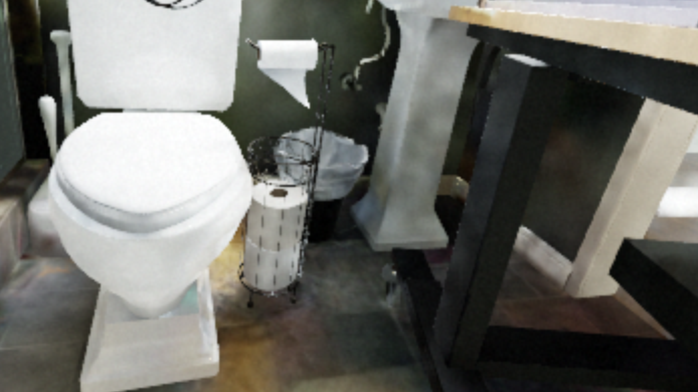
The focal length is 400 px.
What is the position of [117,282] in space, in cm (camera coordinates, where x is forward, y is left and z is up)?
(57.9, 35.1, -12.8)

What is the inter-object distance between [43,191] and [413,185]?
1.058 meters

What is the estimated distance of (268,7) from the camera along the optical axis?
114.0 cm

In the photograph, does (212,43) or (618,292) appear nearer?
(212,43)

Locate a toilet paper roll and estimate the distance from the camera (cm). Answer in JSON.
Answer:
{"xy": [252, 266], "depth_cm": 95.9}

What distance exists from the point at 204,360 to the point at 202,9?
0.787 m

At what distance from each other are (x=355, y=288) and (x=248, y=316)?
30.1 cm

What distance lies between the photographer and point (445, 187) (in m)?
1.731

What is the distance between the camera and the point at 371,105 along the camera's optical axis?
1443mm

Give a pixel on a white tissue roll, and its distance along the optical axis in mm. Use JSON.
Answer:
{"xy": [284, 57], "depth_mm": 745}

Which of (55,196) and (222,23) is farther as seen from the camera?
(222,23)

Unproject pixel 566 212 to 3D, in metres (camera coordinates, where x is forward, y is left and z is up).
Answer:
(1.310, -0.614, -0.031)

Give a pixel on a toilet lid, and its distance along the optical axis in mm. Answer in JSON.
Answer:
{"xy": [151, 157], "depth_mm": 663}

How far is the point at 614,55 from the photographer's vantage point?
435mm

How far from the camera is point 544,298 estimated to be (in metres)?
1.272

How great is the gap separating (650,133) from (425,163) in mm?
528

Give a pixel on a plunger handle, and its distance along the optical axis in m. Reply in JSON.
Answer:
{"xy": [57, 39], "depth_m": 0.867}

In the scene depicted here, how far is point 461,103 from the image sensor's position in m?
1.581

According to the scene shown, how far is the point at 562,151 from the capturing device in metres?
1.300

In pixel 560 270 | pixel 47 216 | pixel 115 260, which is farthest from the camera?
pixel 560 270

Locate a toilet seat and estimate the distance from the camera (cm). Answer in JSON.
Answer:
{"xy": [155, 222], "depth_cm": 55.0}

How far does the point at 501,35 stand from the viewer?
651 mm
